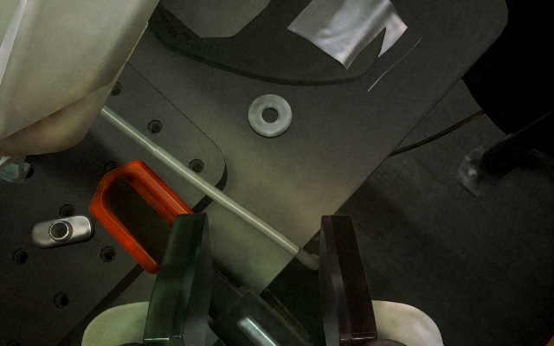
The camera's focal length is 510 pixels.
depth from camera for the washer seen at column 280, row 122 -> 9.0 in.
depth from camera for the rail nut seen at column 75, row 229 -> 8.2 in.
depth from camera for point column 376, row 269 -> 41.3 in.
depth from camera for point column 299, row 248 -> 8.0 in.
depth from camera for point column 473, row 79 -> 43.5 in.
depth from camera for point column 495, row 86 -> 41.6 in.
